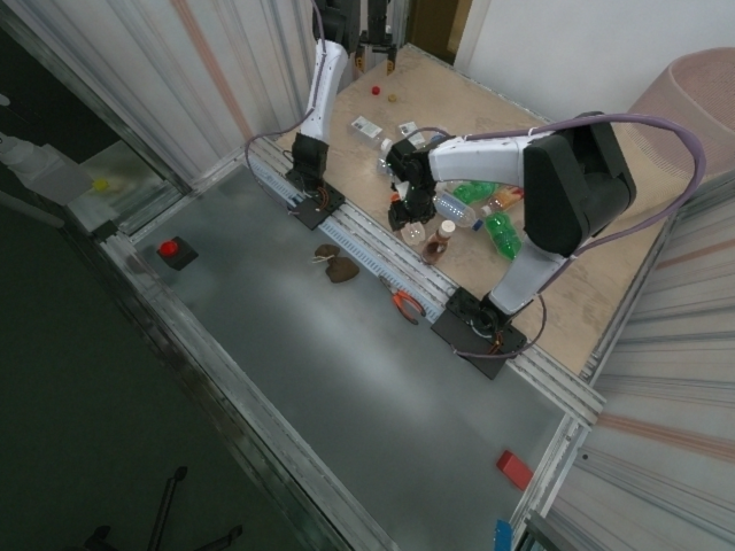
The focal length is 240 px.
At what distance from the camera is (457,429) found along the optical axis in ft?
1.77

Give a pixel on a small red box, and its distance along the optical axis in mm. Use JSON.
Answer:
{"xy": [515, 468], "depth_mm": 491}

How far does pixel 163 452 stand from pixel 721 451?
1.84 metres

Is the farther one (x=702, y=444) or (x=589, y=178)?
(x=702, y=444)

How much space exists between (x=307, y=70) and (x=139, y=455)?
1855 millimetres

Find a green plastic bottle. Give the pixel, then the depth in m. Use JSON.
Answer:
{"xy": [505, 241], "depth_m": 0.636}

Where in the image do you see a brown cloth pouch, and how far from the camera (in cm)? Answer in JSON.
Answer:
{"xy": [348, 270], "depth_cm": 64.9}

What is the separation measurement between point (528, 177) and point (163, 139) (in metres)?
0.85

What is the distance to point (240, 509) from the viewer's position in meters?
1.11

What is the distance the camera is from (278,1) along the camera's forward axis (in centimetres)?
64.1

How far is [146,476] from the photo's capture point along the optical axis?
3.778 ft

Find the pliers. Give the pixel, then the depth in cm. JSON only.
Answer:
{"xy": [392, 286], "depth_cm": 64.0}

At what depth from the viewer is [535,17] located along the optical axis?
76.3 cm

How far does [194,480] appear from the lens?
1148 millimetres

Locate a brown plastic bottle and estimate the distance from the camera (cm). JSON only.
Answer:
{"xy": [428, 257], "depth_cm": 62.7}

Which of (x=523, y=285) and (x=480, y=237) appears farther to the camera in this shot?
(x=480, y=237)

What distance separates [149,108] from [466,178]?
75.6 centimetres

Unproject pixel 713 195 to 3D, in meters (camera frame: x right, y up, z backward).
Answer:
(1.028, 0.237, -0.717)

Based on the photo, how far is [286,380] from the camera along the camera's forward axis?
57.2 cm

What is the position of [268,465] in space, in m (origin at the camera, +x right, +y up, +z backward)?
(-0.213, -0.407, -0.517)

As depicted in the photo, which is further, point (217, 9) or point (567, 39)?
point (567, 39)

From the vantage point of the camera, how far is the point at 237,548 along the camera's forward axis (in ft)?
3.50
